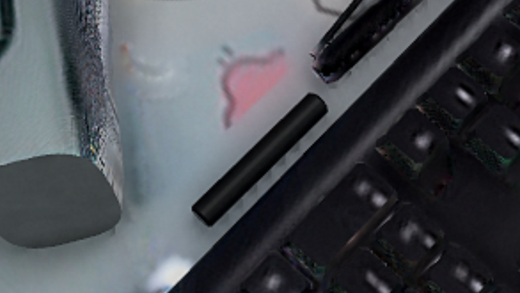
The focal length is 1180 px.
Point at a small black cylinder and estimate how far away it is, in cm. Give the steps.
Position in the image: (265, 162)
Endpoints: (198, 219), (320, 99)
Size in the image = sqrt((320 - 198)^2 + (219 - 99)^2) = 171 px
Actual size ≈ 5.3 cm
Distance = focal length * actual size / size in the image = 1180 * 5.3 / 171 = 36.6 cm
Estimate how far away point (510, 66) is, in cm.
36.8
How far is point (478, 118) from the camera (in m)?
0.373
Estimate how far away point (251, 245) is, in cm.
35.7
